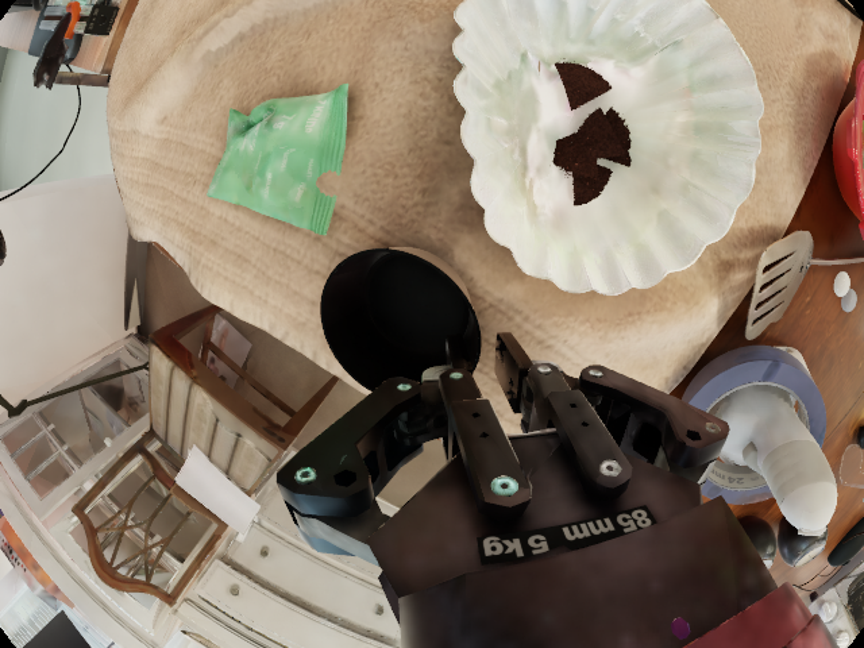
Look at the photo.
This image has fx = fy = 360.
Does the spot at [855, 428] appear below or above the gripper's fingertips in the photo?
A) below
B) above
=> A
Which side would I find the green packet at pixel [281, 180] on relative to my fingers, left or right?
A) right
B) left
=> B
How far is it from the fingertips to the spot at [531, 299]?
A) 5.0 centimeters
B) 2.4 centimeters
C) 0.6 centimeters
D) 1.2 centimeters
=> A
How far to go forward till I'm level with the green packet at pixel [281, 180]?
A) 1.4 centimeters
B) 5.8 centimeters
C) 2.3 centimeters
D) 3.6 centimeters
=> B
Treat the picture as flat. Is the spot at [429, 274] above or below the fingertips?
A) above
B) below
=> A
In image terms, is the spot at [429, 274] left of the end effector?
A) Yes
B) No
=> A
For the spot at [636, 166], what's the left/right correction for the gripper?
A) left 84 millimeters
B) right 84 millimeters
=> B
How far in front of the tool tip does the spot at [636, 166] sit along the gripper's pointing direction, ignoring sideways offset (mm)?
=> 11 millimeters
